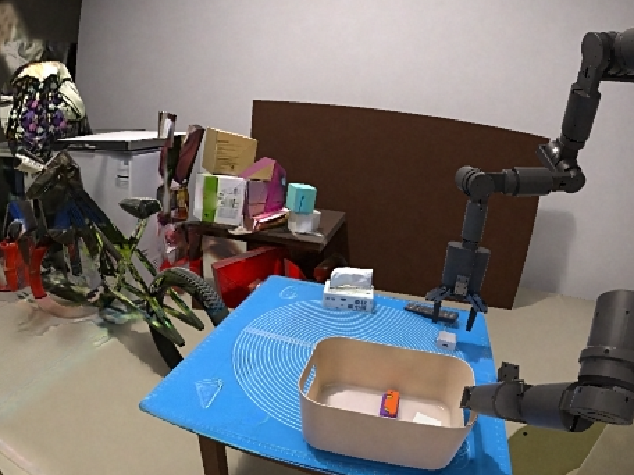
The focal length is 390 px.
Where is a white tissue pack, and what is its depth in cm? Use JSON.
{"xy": [337, 297], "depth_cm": 104.2}
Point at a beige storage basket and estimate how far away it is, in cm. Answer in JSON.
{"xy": [342, 371], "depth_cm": 73.5}
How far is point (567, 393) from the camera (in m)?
0.273
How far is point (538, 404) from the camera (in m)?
0.311
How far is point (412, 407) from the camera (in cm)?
69.5
